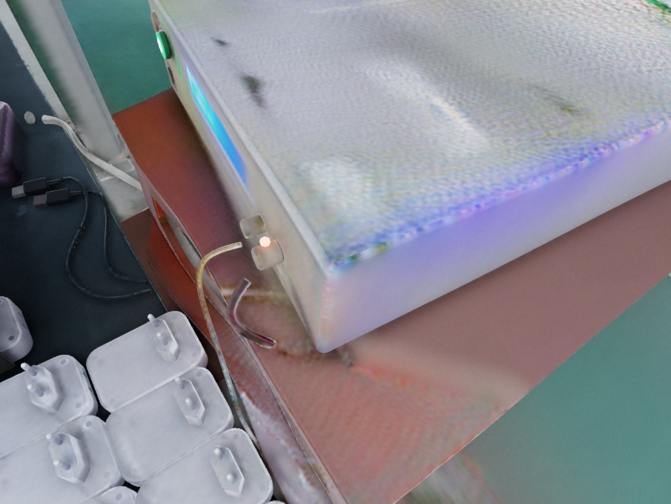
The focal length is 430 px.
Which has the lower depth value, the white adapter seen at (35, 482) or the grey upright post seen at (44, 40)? the white adapter
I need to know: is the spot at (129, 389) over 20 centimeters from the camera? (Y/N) Y
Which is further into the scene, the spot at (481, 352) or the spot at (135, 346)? the spot at (135, 346)
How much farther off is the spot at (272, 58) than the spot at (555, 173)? around 5.6 centimeters
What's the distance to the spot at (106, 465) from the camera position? around 31.2 centimeters
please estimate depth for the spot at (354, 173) around 22.3 centimeters
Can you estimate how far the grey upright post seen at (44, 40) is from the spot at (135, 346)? around 29.9 centimeters
